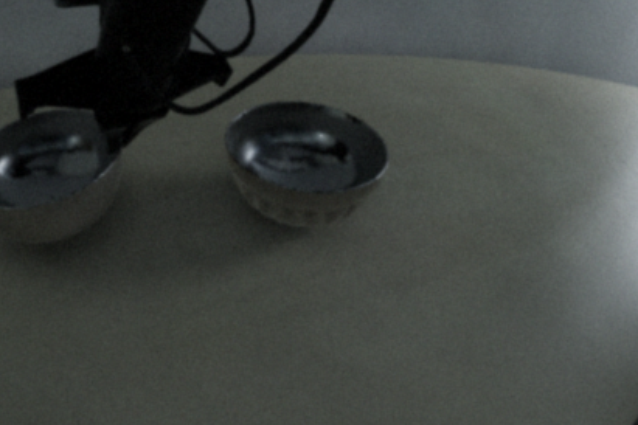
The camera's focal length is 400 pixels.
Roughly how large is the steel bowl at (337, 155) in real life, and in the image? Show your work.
Real span ≈ 13.1 cm
Edge pixels: (228, 164), (388, 164)
Span in the image = 388 − 228 = 160 px
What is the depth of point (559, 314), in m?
0.291
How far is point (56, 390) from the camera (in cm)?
21.1
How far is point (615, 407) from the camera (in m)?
0.219
